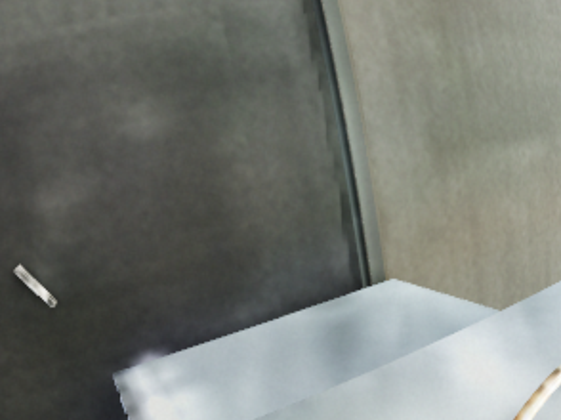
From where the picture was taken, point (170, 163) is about 57.4 cm away.
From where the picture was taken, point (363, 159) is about 65.8 cm away.
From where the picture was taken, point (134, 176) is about 55.7 cm away.
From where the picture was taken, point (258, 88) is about 61.6 cm away.
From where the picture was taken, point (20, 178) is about 50.1 cm away.
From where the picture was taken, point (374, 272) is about 67.7 cm away.
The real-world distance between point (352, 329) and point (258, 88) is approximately 30.8 cm.
